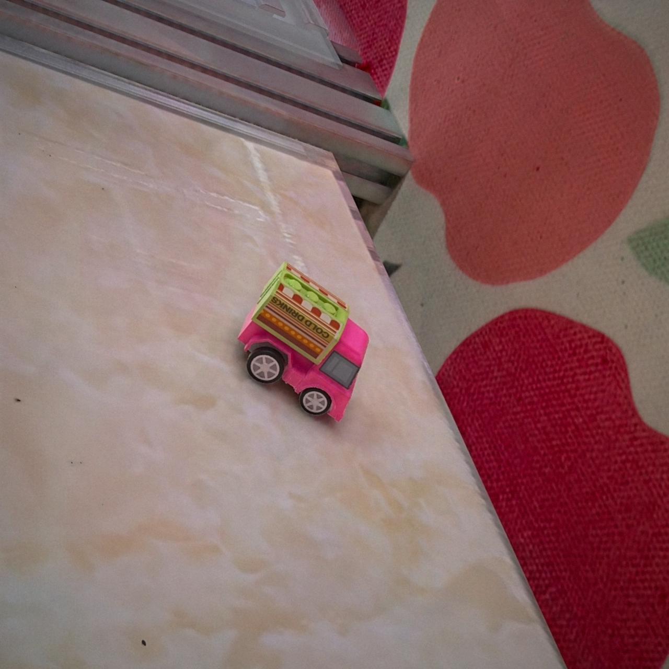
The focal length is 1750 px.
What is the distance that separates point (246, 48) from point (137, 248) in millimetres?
217

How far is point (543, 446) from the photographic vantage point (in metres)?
0.730

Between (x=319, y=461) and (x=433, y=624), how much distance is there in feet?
0.230

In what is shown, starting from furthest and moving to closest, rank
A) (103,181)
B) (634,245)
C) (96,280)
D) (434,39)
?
(434,39) → (634,245) → (103,181) → (96,280)

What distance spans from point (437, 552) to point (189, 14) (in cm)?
31.7

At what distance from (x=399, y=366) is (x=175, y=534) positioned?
179 millimetres

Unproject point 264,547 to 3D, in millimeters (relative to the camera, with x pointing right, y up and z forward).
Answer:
(-22, -67, 554)

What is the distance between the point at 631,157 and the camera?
28.49 inches

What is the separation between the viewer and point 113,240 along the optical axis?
631mm

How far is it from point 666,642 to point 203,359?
20.7cm

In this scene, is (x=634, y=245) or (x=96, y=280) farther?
(x=634, y=245)

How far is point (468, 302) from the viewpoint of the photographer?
0.787 meters

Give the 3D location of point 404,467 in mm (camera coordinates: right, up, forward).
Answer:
(26, -48, 638)

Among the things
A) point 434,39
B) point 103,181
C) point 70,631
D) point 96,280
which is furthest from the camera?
point 434,39

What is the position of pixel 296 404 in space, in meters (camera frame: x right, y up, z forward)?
(-0.014, -0.025, 0.625)

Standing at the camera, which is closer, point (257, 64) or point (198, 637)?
point (198, 637)

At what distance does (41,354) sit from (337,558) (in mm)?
117

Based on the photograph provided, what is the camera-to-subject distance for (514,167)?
0.782 m

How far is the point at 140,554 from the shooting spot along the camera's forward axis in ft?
1.693

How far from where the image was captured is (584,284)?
73.0 cm

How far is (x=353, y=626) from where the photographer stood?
1.811 ft

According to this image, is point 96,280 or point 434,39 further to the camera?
point 434,39

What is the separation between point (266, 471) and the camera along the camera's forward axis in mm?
584
